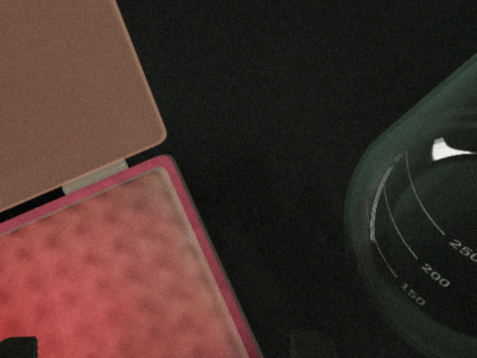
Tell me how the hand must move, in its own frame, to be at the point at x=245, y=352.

Right 0.022 m / down 0.015 m / forward 0.027 m.

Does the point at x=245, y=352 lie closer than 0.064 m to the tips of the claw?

Yes.

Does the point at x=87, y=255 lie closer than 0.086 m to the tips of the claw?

Yes.

